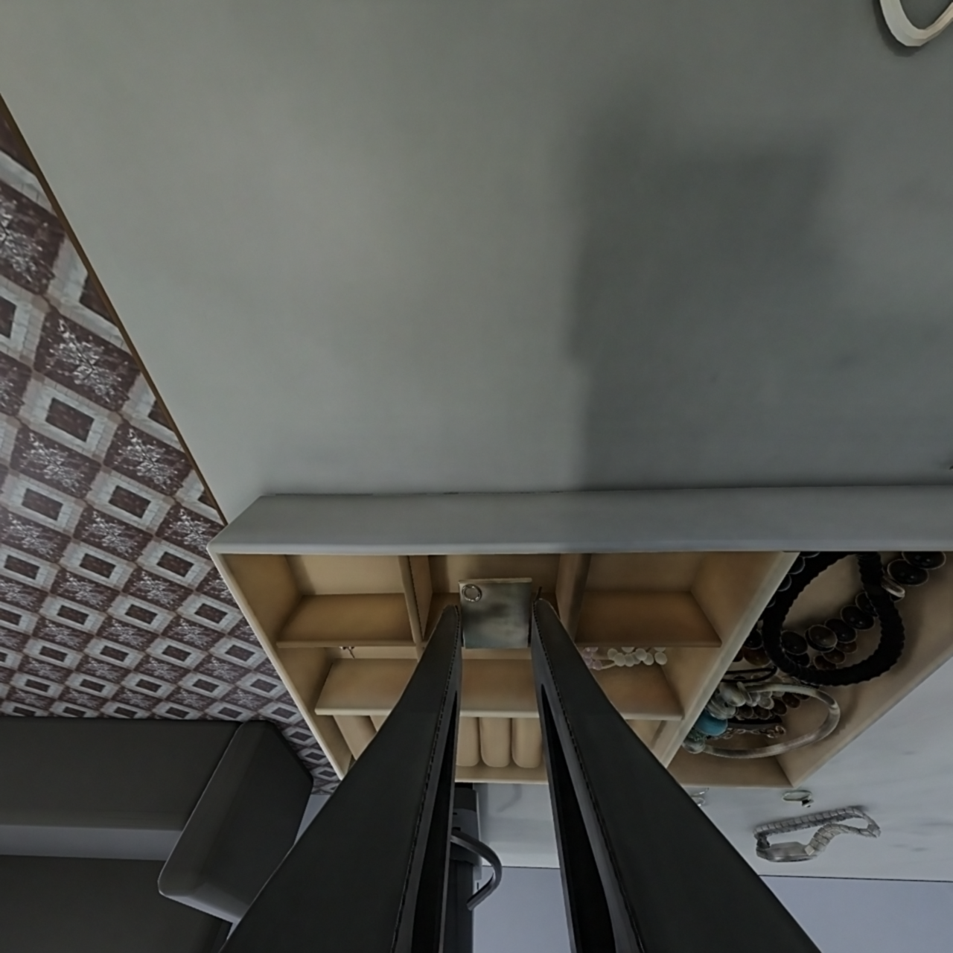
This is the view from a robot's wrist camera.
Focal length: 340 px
planar end effector move to the silver beaded bangle ... 8.5cm to the right; 6.1cm down.
the silver beaded bangle distance along gripper axis ... 0.6cm.
